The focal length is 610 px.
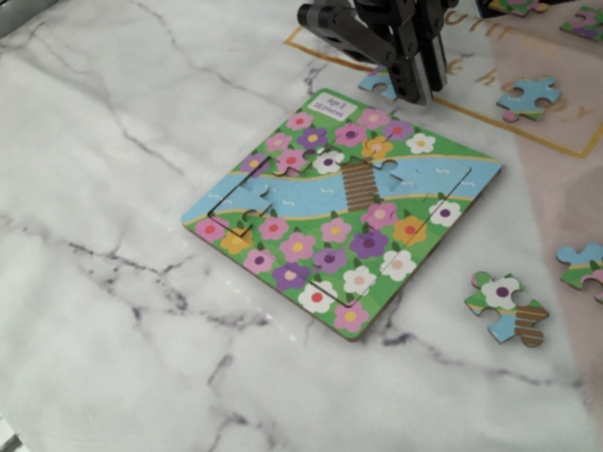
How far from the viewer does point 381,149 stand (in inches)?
15.73

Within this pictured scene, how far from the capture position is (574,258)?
0.326 metres

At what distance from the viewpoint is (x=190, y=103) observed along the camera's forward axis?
0.478 metres

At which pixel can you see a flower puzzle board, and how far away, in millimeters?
(330, 193), 389 millimeters

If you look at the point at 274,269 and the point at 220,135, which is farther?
the point at 220,135

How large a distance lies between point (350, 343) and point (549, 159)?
171 mm

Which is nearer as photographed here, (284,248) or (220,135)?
(284,248)

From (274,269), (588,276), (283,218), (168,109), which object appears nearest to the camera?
(588,276)

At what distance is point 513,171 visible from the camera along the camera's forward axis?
0.374 m

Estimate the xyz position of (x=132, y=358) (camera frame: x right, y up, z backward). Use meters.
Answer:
(-0.096, -0.075, -0.347)

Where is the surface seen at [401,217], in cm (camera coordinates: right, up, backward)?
(6.0, 0.5, -36.2)

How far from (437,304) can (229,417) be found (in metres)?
0.125

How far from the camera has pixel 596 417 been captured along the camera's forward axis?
0.272m

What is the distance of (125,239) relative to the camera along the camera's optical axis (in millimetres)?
404

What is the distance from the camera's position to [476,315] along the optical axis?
0.320 m

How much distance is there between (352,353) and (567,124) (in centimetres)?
20.5

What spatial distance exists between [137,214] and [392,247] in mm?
179

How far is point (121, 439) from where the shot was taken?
31.9 cm
